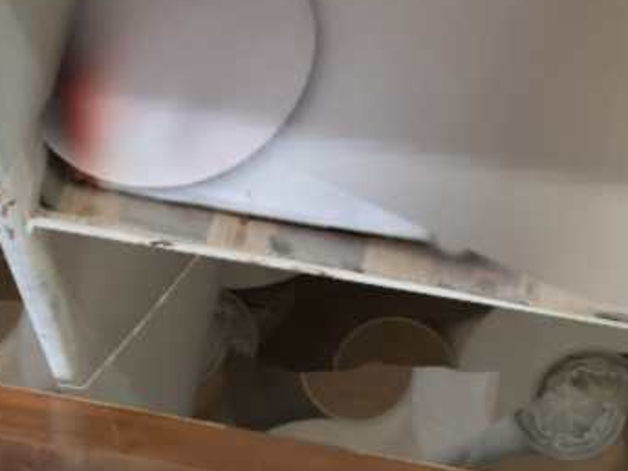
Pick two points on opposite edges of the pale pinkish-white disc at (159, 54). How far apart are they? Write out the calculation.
Real span ~ 11.6 cm
Opposite edges: (71, 28), (298, 97)
Span in the image = sqrt((298 - 71)**2 + (97 - 28)**2) = 237 px
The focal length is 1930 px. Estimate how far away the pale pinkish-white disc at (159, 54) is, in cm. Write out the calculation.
Depth = focal length * real span / span in the image = 1930 * 11.6 / 237 = 94.5 cm
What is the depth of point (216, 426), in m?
1.088
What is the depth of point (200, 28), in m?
0.930
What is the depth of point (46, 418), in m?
1.093
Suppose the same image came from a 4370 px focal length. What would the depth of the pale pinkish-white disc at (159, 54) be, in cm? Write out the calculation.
Depth = focal length * real span / span in the image = 4370 * 11.6 / 237 = 213.9 cm
